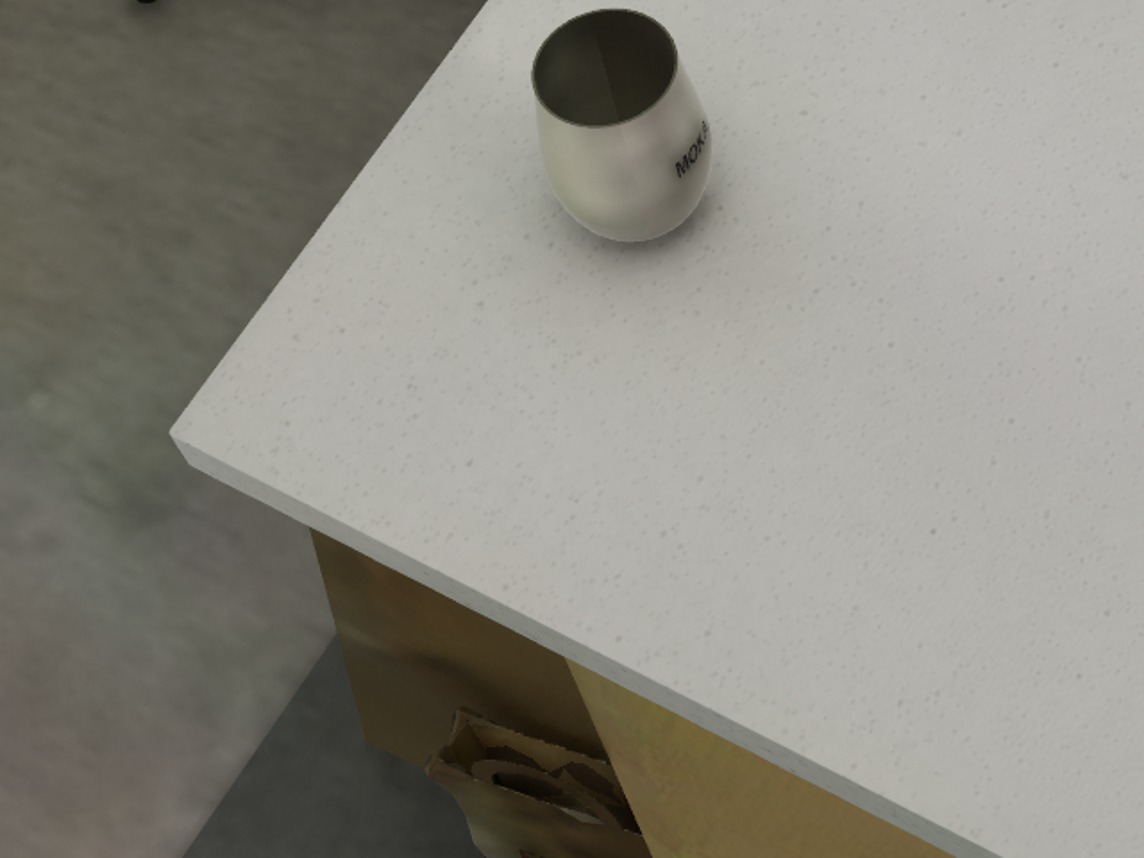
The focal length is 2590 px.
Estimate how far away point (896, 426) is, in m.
1.270
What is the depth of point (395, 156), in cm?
140.7
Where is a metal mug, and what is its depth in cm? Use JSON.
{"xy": [635, 149], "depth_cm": 126.8}
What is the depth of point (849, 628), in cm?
122.2
